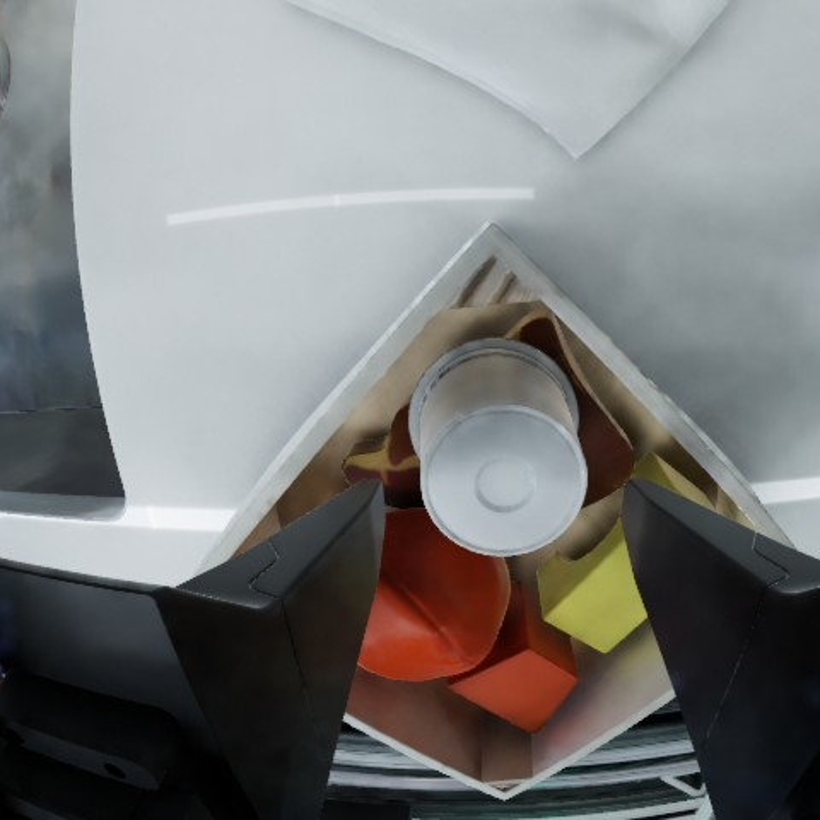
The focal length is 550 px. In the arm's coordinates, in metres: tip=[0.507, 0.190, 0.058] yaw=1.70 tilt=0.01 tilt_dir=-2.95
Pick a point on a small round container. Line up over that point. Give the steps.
Small round container: at (509, 438)
Spot straight below the gripper: (502, 485)
Error right in the picture ≈ 0.002 m
Error up in the picture ≈ 0.012 m
Picture right, in the arm's axes = (cos(yaw), sin(yaw)) = (cos(1.70), sin(1.70)) = (-0.129, 0.992)
Picture up, in the arm's axes = (-sin(yaw), cos(yaw)) = (-0.992, -0.129)
Move = error right × picture right + error up × picture up = 0.002 × (-0.129, 0.992) + 0.012 × (-0.992, -0.129) = (-0.012, 0.000) m
New position = tip + move = (0.507, 0.190) + (-0.012, 0.000) = (0.495, 0.190) m
Distance to move = √((-0.012)² + 0.000²) = 0.012 m
Lined up already (within 0.02 m)? 0.012 < 0.02, so yes
